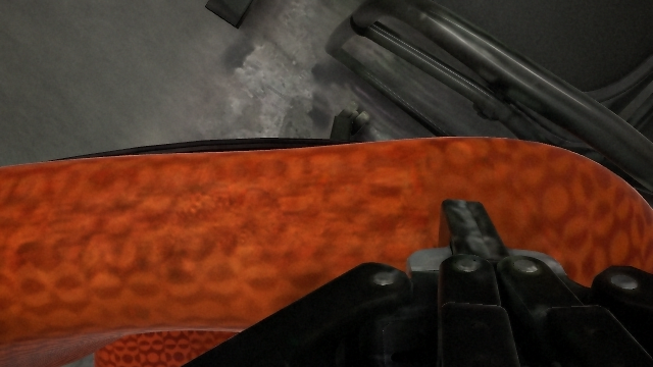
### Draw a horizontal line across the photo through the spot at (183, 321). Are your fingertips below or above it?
Above

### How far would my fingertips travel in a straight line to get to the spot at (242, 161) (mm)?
99 millimeters

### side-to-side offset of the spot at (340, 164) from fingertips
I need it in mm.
Left 36 millimeters

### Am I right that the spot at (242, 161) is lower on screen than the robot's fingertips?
No

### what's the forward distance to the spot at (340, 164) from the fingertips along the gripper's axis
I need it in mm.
62 millimeters

